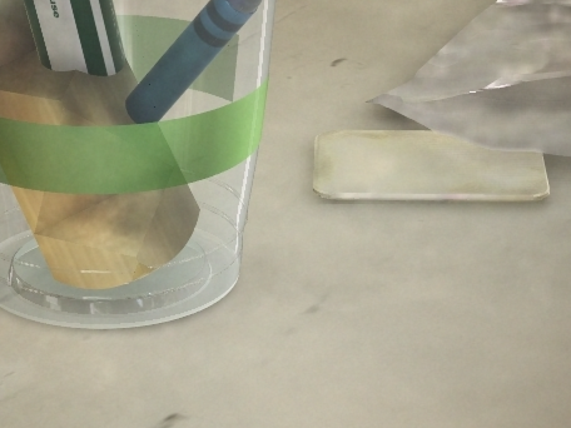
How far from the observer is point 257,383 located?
435mm

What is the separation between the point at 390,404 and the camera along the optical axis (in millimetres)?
427

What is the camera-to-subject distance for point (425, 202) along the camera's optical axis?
0.515 metres

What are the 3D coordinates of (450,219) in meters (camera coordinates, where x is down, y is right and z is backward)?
(0.001, 0.035, -0.506)

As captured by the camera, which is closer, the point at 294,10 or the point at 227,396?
the point at 227,396

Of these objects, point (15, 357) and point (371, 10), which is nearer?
point (15, 357)

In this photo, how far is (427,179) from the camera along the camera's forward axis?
1.707 ft

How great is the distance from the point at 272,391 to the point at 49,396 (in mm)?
41

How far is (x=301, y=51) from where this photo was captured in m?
0.607

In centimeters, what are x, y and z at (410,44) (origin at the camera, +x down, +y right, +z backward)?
(-4.4, 3.2, -61.3)

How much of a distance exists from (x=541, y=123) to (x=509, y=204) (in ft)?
0.126

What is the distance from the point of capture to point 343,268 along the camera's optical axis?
1.583 feet

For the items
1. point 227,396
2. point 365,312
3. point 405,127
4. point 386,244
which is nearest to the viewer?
point 227,396

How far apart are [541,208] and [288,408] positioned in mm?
108

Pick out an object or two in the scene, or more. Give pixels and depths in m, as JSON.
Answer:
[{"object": "pale rounded slab", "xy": [411, 160], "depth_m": 0.531}]

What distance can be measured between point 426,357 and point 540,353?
0.022 metres

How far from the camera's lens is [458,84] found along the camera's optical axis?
0.571 meters

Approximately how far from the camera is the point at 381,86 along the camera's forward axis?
1.912 ft
